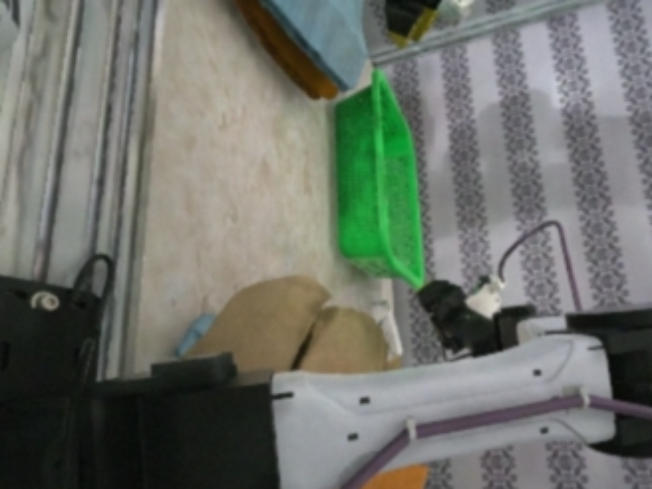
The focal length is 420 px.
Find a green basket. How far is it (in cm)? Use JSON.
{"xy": [364, 241], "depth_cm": 69.2}
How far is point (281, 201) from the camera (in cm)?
55.8
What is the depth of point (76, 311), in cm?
27.1
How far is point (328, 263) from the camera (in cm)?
68.0
